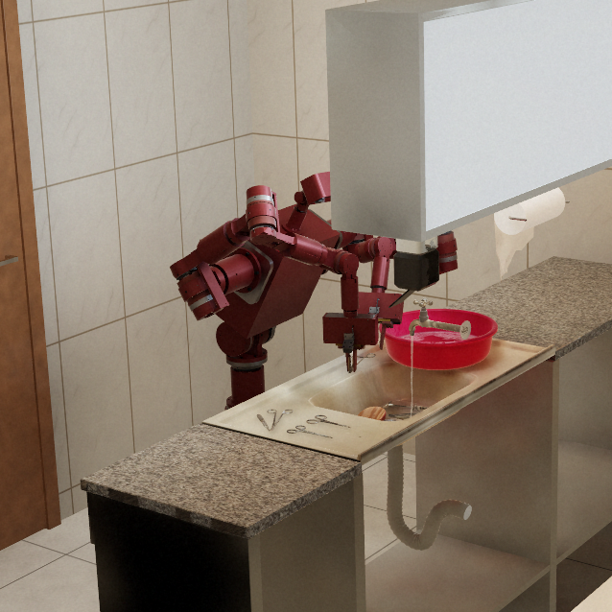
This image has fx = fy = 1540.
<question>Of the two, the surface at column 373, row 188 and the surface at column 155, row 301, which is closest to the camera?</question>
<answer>The surface at column 373, row 188</answer>
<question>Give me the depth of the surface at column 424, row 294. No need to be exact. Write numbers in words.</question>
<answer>Nineteen feet</answer>
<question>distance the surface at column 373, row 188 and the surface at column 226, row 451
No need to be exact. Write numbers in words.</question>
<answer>Three feet</answer>
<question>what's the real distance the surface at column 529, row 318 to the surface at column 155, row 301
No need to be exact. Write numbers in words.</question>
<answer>Five feet</answer>
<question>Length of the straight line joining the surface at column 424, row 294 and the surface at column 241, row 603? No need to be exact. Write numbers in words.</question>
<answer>Nine feet</answer>
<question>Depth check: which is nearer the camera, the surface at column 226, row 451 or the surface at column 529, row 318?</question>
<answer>The surface at column 226, row 451</answer>
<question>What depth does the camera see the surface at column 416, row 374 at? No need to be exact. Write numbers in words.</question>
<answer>Fourteen feet</answer>
